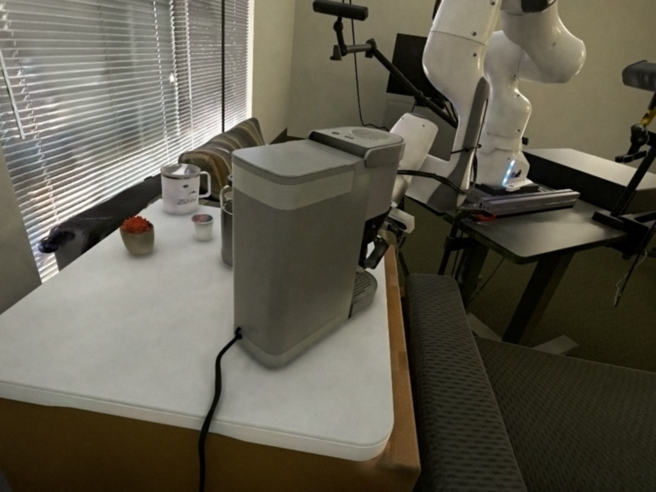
Camera distance of the black power cord at (213, 409)? 46.3 centimeters
What's the length of the vector from the black power cord at (213, 409) to the white container at (180, 200)? 58.4 centimeters
Distance of the gray coffee maker at (297, 182) from the lens? 40.6 centimeters
